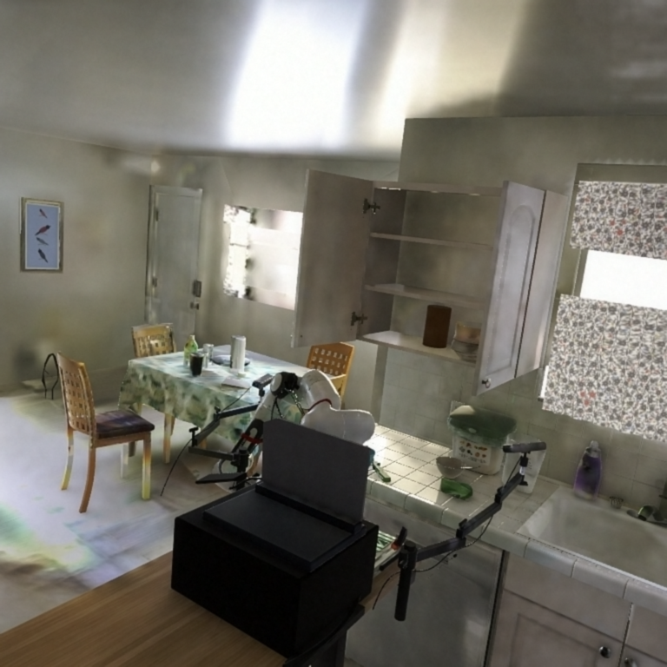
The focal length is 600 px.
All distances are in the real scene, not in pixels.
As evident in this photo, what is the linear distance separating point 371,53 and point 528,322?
1167mm

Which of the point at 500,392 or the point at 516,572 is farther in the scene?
the point at 500,392

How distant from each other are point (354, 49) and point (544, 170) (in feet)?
3.57

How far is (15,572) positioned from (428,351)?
2389 mm

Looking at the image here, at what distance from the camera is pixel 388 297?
2.94 meters

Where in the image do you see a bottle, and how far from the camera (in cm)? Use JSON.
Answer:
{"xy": [591, 456], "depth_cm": 241.8}

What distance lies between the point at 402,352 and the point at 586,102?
136.5 cm

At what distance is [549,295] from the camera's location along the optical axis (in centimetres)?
250.1

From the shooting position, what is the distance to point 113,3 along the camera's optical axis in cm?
159.5

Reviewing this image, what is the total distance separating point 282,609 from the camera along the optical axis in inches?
55.90

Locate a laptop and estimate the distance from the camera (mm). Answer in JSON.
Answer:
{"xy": [293, 501], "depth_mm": 1676}

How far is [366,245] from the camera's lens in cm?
268.0

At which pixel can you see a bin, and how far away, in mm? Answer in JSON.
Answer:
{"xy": [483, 437], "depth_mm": 2538}

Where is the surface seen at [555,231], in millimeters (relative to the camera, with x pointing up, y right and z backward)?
(410, 892, -2397)

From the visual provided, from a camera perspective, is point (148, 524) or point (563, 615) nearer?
point (563, 615)

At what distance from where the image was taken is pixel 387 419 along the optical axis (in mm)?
3065

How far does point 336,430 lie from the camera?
1.91 metres

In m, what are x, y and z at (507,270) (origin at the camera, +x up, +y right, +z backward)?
(0.217, 0.600, -2.057)

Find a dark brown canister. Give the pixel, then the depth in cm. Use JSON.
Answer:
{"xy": [435, 322], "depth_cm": 266.0}

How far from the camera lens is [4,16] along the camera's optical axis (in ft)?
5.99

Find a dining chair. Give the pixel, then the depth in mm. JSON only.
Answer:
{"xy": [108, 429], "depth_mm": 3708}

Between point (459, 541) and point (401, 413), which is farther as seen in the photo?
point (401, 413)
